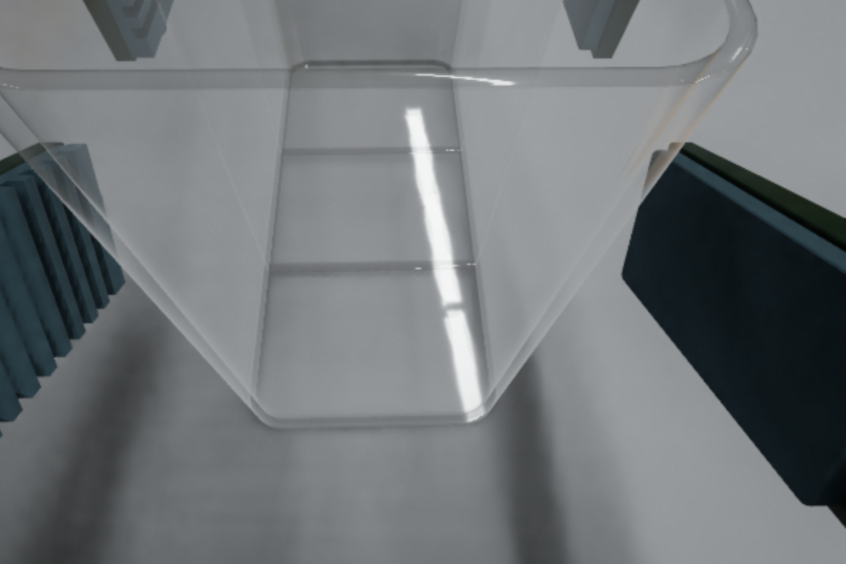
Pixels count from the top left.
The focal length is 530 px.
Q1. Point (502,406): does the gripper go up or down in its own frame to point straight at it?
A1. Go down.

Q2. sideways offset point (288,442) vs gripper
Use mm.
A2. Probably 20 mm left.

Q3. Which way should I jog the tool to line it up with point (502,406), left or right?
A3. I'd say right.

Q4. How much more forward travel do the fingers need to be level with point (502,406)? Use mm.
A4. Point (502,406) is 14 mm ahead.

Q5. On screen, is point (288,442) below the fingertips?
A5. Yes.

